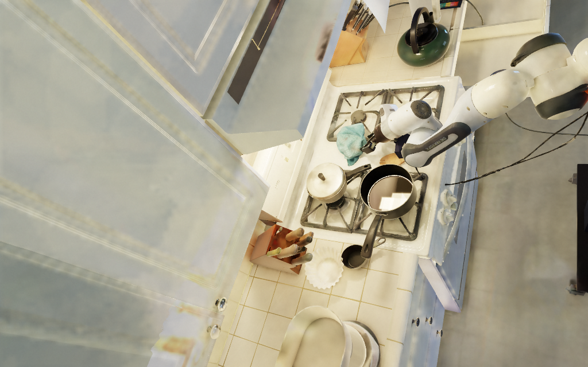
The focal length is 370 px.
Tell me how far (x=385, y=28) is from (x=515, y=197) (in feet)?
4.048

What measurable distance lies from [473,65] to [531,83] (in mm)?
847

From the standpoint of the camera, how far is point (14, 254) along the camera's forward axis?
51.9 cm

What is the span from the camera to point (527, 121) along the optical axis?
223.6cm

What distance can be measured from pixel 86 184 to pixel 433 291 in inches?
55.50

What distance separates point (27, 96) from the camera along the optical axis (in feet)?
1.710

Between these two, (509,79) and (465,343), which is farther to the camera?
(465,343)

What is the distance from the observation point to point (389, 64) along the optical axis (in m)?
1.686

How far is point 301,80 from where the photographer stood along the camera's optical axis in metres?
0.896

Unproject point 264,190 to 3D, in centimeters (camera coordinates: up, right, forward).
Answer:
(-1.9, -8.0, 101.6)

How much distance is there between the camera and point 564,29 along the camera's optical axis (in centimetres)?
242.2

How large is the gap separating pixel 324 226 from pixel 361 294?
0.299m

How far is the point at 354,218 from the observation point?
1399 mm

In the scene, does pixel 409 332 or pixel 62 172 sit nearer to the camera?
pixel 62 172

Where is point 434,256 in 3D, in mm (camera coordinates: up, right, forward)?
(-245, 472, 1253)

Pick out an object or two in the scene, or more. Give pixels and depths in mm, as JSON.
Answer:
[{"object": "black saucepan", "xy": [382, 182], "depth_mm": 1379}, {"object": "light blue panel", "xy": [461, 299], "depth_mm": 1844}, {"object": "dark green kettle", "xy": [409, 54], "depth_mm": 1555}, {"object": "teal cloth", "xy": [351, 144], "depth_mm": 1517}, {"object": "small black container", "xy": [351, 256], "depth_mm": 1327}, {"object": "grate", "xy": [310, 225], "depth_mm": 1475}]

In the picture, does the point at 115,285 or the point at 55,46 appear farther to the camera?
the point at 115,285

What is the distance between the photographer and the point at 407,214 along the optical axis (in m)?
1.351
